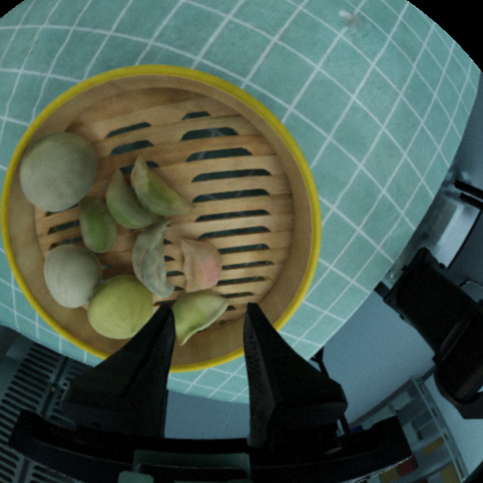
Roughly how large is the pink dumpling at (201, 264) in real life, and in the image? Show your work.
Actual size ~ 3.4 cm
Endpoints: (199, 241), (205, 288)
Size in the image = sqrt((205 - 199)**2 + (288 - 241)**2) = 47 px
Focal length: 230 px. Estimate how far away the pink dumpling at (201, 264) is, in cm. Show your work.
Distance = focal length * actual size / size in the image = 230 * 3.4 / 47 = 16.6 cm
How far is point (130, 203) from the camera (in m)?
0.135
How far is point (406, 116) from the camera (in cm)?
12.6
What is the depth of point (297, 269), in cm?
15.7
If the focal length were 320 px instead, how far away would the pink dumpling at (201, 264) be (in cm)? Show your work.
Distance = focal length * actual size / size in the image = 320 * 3.4 / 47 = 23.1 cm
